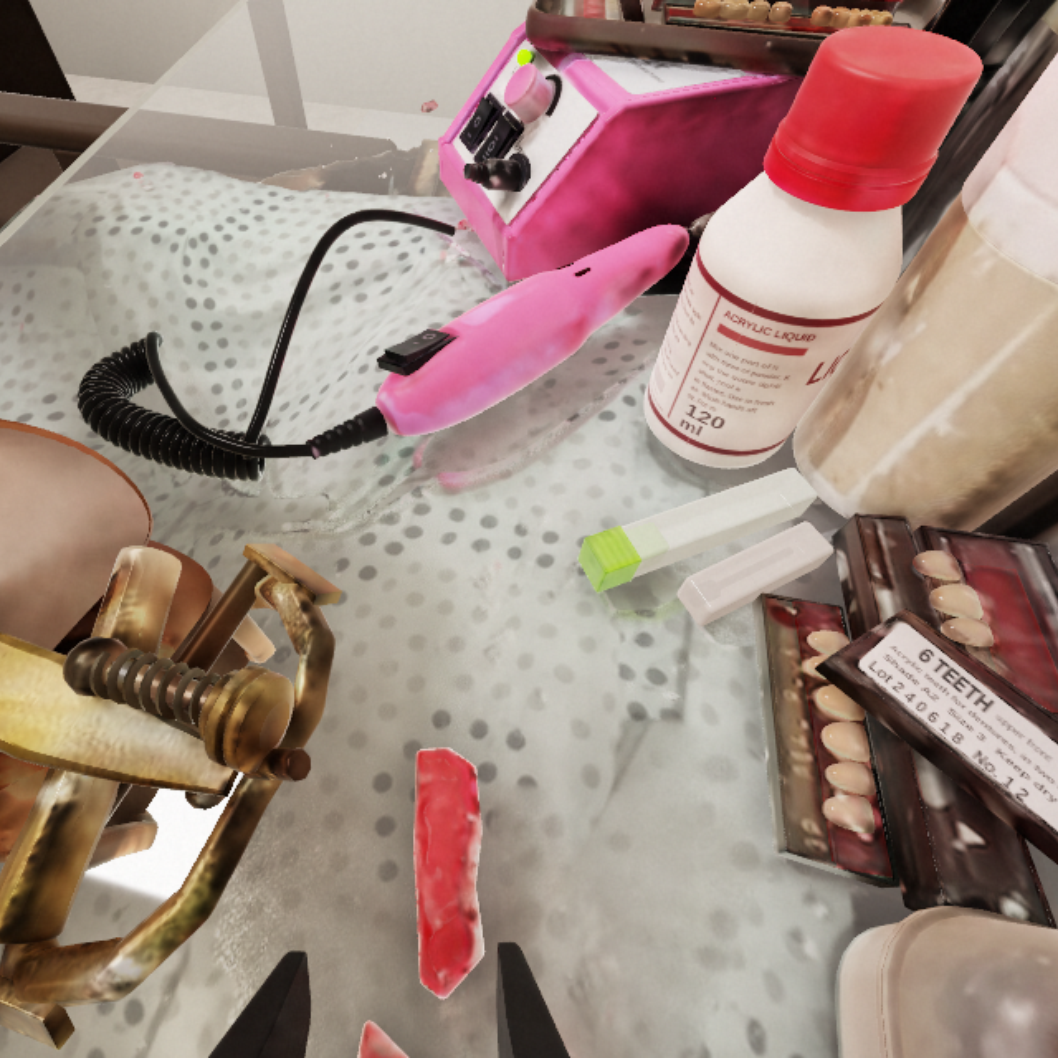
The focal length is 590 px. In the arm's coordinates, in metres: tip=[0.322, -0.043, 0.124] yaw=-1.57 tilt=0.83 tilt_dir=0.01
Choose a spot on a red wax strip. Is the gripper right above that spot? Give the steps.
Red wax strip: pixel (443, 810)
Spot straight below the gripper: (411, 964)
Offset right in the picture ~ 0.006 m
Offset up in the picture ~ 0.027 m
Picture right, in the arm's axes = (cos(yaw), sin(yaw)) = (cos(-1.57), sin(-1.57)) = (0.001, -1.000)
Picture up, in the arm's axes = (-sin(yaw), cos(yaw)) = (1.000, 0.001)
Move = offset right * picture right + offset up * picture up = 0.006 * (0.001, -1.000) + 0.027 * (1.000, 0.001) = (0.027, -0.006) m
Goal = tip + move = (0.322, -0.043) + (0.027, -0.006) = (0.349, -0.049) m
Distance to move = sqrt(0.027**2 + (-0.006)**2) = 0.028 m
Lined up (within 0.02 m)? 0.028 >= 0.02, so no
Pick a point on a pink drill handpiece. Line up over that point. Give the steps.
Pink drill handpiece: pixel (513, 324)
Spot straight below the gripper: (411, 964)
Offset right in the picture ~ 0.025 m
Offset up in the picture ~ 0.156 m
Picture right, in the arm's axes = (cos(yaw), sin(yaw)) = (cos(-1.57), sin(-1.57)) = (0.001, -1.000)
Picture up, in the arm's axes = (-sin(yaw), cos(yaw)) = (1.000, 0.001)
Move = offset right * picture right + offset up * picture up = 0.025 * (0.001, -1.000) + 0.156 * (1.000, 0.001) = (0.156, -0.025) m
Goal = tip + move = (0.322, -0.043) + (0.156, -0.025) = (0.478, -0.068) m
Distance to move = sqrt(0.156**2 + (-0.025)**2) = 0.158 m
Lined up to begin with (within 0.02 m)? 0.158 >= 0.02, so no
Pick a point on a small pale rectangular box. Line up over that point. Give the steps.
Small pale rectangular box: pixel (751, 567)
Spot straight below the gripper: (411, 964)
Offset right in the picture ~ 0.085 m
Offset up in the picture ~ 0.084 m
Picture right, in the arm's axes = (cos(yaw), sin(yaw)) = (cos(-1.57), sin(-1.57)) = (0.001, -1.000)
Picture up, in the arm's axes = (-sin(yaw), cos(yaw)) = (1.000, 0.001)
Move = offset right * picture right + offset up * picture up = 0.085 * (0.001, -1.000) + 0.084 * (1.000, 0.001) = (0.084, -0.085) m
Goal = tip + move = (0.322, -0.043) + (0.084, -0.085) = (0.406, -0.128) m
Distance to move = sqrt(0.084**2 + (-0.085)**2) = 0.120 m
Lined up to begin with (within 0.02 m)? 0.120 >= 0.02, so no
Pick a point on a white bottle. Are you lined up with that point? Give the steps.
White bottle: pixel (752, 262)
Spot straight below the gripper: (411, 964)
Offset right in the picture ~ 0.075 m
Offset up in the picture ~ 0.132 m
Picture right, in the arm's axes = (cos(yaw), sin(yaw)) = (cos(-1.57), sin(-1.57)) = (0.001, -1.000)
Picture up, in the arm's axes = (-sin(yaw), cos(yaw)) = (1.000, 0.001)
Move = offset right * picture right + offset up * picture up = 0.075 * (0.001, -1.000) + 0.132 * (1.000, 0.001) = (0.132, -0.075) m
Goal = tip + move = (0.322, -0.043) + (0.132, -0.075) = (0.454, -0.118) m
Distance to move = sqrt(0.132**2 + (-0.075)**2) = 0.152 m
Lined up (within 0.02 m)? 0.152 >= 0.02, so no
